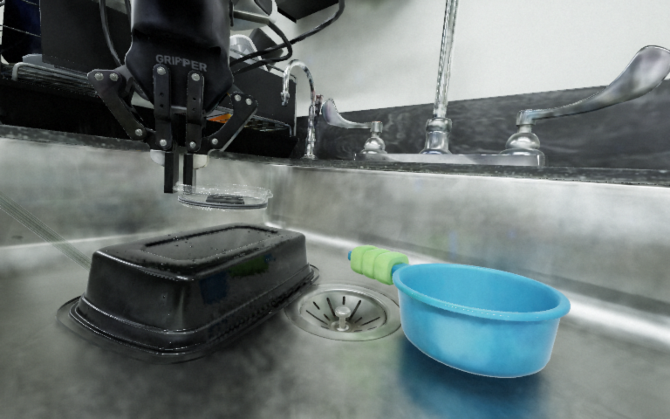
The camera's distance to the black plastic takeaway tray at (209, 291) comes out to twenty centimetres.
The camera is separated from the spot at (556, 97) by thirty-five centimetres.
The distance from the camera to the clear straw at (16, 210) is twenty-four centimetres.
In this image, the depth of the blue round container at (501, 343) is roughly sixteen centimetres.
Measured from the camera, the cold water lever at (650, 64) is twenty-four centimetres away.
